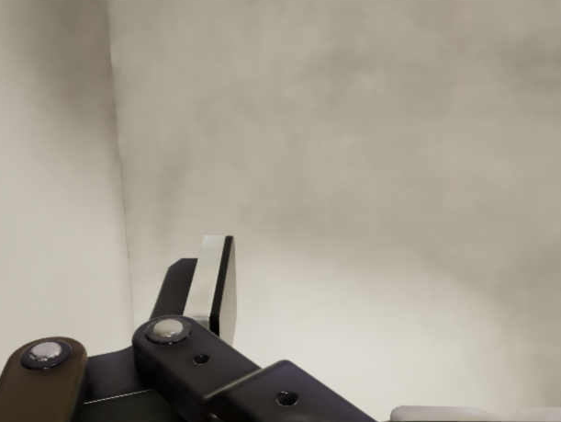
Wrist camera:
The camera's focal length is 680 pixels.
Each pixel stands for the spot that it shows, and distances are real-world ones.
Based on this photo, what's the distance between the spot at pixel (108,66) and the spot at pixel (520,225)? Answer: about 224 mm
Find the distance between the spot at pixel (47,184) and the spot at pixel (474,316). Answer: about 279 mm
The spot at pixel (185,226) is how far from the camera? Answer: about 215 mm
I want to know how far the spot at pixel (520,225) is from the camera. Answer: about 149 mm
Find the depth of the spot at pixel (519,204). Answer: about 148 mm
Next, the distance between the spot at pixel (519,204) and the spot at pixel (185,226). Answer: about 106 mm
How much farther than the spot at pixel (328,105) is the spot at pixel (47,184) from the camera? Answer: about 207 mm
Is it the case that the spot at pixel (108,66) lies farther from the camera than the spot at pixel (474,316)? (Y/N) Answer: Y
